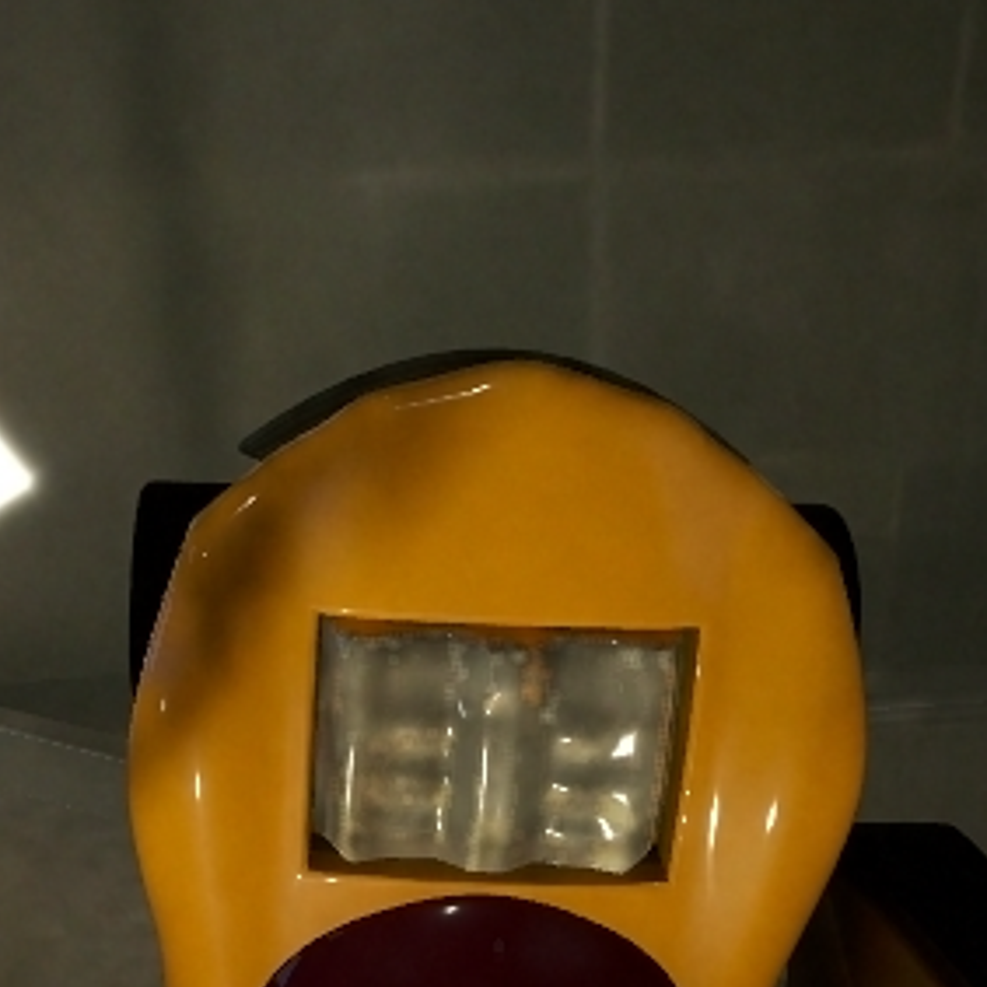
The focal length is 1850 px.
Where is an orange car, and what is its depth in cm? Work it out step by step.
Pixel: (397, 908)
Edge pixels: (140, 868), (835, 868)
Size in pixels = 835 - 140 = 695 px
Real size ≈ 2.9 cm
Depth = focal length * real size / size in pixels = 1850 * 2.9 / 695 = 7.7 cm
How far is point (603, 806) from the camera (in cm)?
7.6
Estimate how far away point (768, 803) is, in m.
0.075
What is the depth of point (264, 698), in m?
0.074
